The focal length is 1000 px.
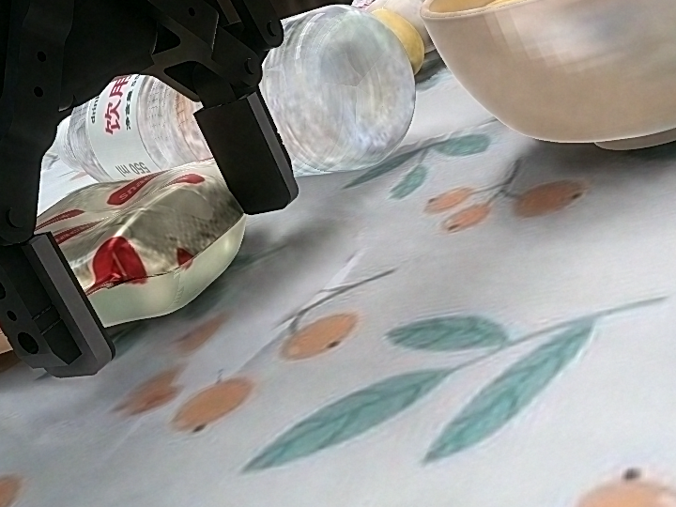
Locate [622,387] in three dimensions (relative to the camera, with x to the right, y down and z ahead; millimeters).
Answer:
(49, 23, 170)

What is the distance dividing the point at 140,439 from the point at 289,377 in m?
0.04

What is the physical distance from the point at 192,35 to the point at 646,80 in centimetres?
12.7

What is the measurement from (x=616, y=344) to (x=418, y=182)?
154 millimetres

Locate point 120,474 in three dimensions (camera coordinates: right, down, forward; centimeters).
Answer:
(-4.8, 4.9, 22.4)

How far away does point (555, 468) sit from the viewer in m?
0.16

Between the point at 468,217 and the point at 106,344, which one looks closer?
the point at 106,344

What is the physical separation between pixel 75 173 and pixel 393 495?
0.49 metres

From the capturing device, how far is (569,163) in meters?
0.29

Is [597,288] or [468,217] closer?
[597,288]

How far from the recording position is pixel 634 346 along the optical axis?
0.609 feet

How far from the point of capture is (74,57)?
0.849 ft

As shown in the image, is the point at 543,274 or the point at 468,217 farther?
the point at 468,217

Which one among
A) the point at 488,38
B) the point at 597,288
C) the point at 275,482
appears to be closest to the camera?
the point at 275,482

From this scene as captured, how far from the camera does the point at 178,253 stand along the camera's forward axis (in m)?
0.30

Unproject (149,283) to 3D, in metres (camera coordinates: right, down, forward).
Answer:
(-0.055, 0.009, 0.295)

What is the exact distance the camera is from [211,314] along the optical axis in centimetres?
29.7

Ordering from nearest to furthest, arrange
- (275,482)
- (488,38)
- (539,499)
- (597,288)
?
(539,499)
(275,482)
(597,288)
(488,38)

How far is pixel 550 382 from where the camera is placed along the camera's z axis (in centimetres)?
18.6

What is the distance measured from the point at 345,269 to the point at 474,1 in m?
0.10

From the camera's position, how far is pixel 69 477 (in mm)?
233

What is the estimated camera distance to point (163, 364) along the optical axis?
0.903 ft

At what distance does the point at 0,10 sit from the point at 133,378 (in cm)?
10.0
